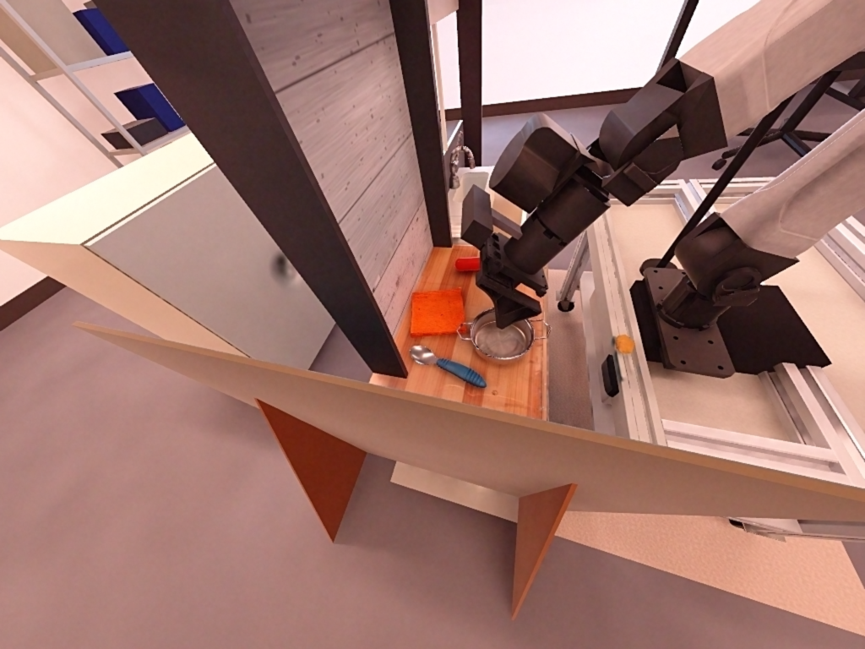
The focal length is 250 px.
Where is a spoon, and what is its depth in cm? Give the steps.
Location: (456, 368)
Endpoints: (409, 350), (484, 380)
Apparent size = √((484 − 409)² + (380 − 350)²) = 81 px
Physical size ≈ 13.1 cm
Depth = focal length × physical size ÷ apparent size = 250 × 13.1 ÷ 81 = 40.4 cm
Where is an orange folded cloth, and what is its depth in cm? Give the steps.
Location: (434, 305)
Endpoints: (411, 315), (463, 309)
Apparent size = √((463 − 411)² + (315 − 309)²) = 52 px
Physical size ≈ 9.5 cm
Depth = focal length × physical size ÷ apparent size = 250 × 9.5 ÷ 52 = 45.7 cm
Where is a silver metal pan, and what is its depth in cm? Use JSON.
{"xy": [489, 333], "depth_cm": 42.7}
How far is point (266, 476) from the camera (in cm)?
83.9
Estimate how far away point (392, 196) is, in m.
0.377
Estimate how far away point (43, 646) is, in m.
0.670
